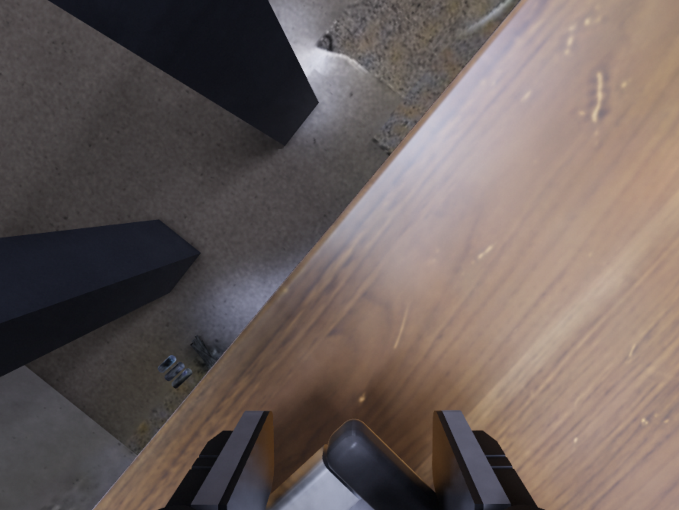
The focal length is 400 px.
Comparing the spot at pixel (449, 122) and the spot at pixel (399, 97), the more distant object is the spot at pixel (399, 97).
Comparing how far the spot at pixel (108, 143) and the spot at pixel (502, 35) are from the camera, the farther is the spot at pixel (108, 143).
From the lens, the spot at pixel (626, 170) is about 176 millimetres away.
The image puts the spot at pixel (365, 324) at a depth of 194 millimetres.
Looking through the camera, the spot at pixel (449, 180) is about 181 millimetres away.
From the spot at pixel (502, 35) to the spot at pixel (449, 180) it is 66 millimetres.
